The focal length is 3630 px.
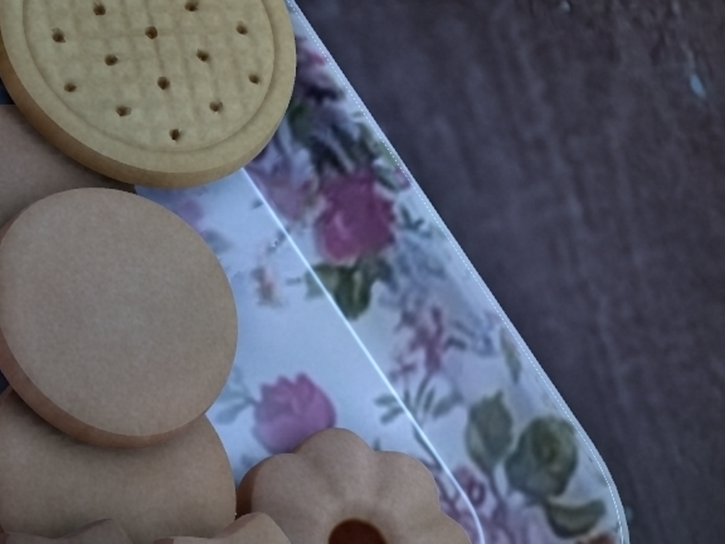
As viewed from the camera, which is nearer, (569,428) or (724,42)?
(569,428)

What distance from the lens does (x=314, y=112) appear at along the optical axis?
60.2cm

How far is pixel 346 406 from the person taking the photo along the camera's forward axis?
591 millimetres

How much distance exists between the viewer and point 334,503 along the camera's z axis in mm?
572

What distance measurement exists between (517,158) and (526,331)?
33mm

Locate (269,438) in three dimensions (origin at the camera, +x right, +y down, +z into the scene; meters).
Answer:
(-0.015, 0.027, 0.582)

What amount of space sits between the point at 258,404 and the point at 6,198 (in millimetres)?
53

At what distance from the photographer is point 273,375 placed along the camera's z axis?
58.7 cm

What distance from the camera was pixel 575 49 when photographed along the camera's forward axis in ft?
2.125

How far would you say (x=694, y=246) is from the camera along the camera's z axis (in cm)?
64.2

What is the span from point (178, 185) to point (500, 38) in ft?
0.282

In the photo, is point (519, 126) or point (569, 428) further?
point (519, 126)

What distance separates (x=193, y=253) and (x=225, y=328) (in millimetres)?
13

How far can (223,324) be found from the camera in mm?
570

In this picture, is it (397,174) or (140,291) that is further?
(397,174)

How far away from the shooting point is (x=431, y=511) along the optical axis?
581 millimetres

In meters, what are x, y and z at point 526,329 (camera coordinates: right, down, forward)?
(0.028, 0.010, 0.618)

